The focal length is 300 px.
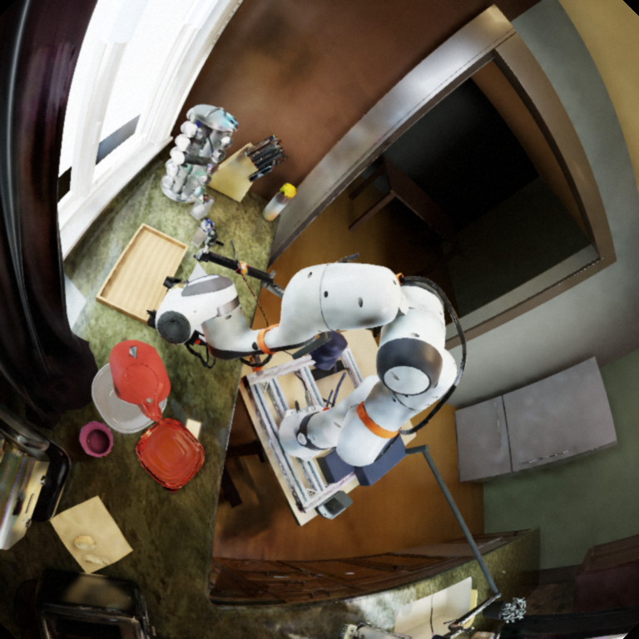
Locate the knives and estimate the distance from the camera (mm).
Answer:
[264, 169], 1064 mm

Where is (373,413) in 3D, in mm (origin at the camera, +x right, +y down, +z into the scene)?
(115, 200, 616)

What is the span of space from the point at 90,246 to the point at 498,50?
4.828 feet

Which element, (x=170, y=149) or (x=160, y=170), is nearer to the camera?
(x=160, y=170)

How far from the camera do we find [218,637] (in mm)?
442

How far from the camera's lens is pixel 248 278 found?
3.449ft

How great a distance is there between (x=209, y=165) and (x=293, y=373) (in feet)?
2.67

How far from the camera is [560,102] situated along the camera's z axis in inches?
26.98

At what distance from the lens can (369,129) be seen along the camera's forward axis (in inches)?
37.81

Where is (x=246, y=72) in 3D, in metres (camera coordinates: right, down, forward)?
(-0.264, -0.894, 0.825)

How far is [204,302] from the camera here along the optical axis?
0.55 m

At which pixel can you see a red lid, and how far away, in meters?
[159, 454], 0.623 meters

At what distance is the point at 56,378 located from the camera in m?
0.50

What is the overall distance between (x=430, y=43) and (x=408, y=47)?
8.2 centimetres

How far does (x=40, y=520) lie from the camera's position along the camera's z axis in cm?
34.2

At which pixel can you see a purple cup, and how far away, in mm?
(102, 440), 538 mm

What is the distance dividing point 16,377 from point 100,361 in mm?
252

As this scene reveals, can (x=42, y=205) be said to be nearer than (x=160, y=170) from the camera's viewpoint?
Yes

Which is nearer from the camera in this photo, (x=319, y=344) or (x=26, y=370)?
(x=26, y=370)

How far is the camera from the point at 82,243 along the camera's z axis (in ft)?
2.29
